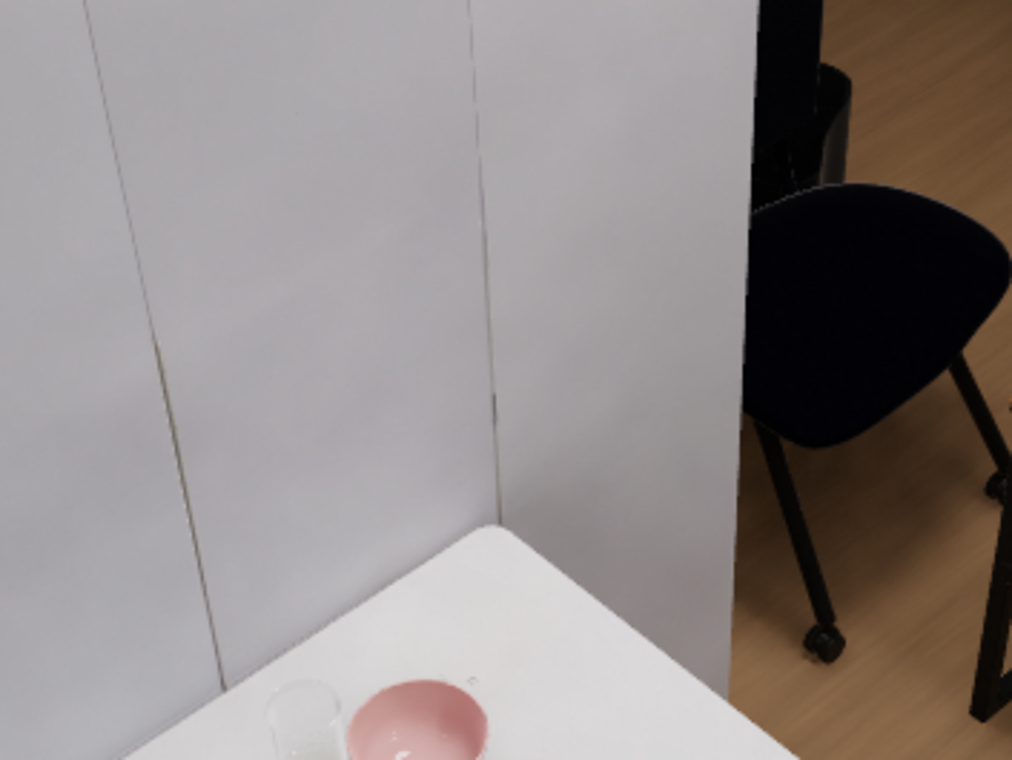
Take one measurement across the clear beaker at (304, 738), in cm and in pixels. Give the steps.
True span ~ 7.3 cm
Opposite edges: (272, 742), (343, 734)
Apparent span = sqrt((343 - 272)**2 + (742 - 734)**2) = 71 px
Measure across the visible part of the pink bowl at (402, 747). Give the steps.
True span ~ 14.7 cm
Opposite edges: (346, 744), (487, 744)
Apparent span = 487 - 346 = 141 px
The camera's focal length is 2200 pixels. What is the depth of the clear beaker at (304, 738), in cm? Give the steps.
Distance = focal length * true span / apparent span = 2200 * 7.3 / 71 = 226.2 cm
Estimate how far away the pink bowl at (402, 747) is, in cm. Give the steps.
Distance = focal length * true span / apparent span = 2200 * 14.7 / 141 = 229.4 cm
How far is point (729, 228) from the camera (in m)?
2.647
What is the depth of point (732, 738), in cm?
239.0
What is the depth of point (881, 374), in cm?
317.1
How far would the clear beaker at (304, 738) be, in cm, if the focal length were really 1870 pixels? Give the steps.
Distance = focal length * true span / apparent span = 1870 * 7.3 / 71 = 192.3 cm
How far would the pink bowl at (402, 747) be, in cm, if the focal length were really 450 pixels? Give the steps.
Distance = focal length * true span / apparent span = 450 * 14.7 / 141 = 46.9 cm
